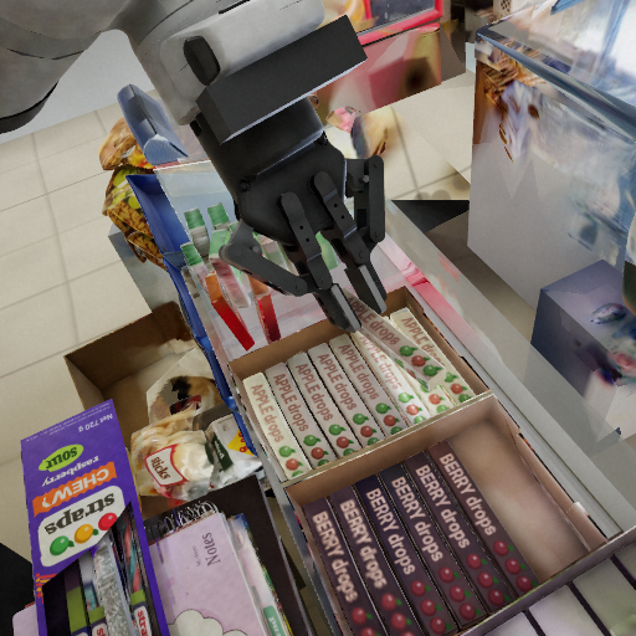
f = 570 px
The vector from the white candy box at (x=375, y=329) to the dark purple candy box at (x=403, y=622) has a length of 18 cm.
The surface at (x=87, y=450) and the surface at (x=165, y=360) sit about 84 cm from each other.
The white candy box at (x=375, y=329) appears at a camera distance of 39 cm.
In the depth comparison of the dark purple candy box at (x=403, y=622) and the surface at (x=87, y=450), the closer one is the dark purple candy box at (x=403, y=622).
Of the surface at (x=80, y=477) and the surface at (x=615, y=573), the one nearer the lens is the surface at (x=615, y=573).
